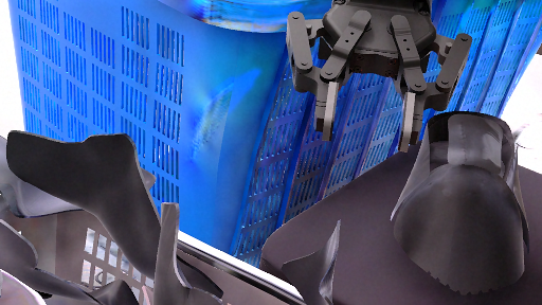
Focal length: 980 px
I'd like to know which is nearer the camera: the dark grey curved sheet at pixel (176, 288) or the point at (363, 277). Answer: dark grey curved sheet at pixel (176, 288)
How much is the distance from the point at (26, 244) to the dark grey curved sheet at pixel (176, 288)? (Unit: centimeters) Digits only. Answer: 10.8
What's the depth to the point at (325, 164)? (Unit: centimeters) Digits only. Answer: 113.2
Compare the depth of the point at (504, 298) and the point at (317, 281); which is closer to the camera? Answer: point at (317, 281)
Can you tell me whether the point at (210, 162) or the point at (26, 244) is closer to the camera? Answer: point at (26, 244)
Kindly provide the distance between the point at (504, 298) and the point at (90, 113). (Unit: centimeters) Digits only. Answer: 53.7
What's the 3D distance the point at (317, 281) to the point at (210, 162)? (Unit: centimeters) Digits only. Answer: 36.9
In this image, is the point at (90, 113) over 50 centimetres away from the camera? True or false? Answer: True.
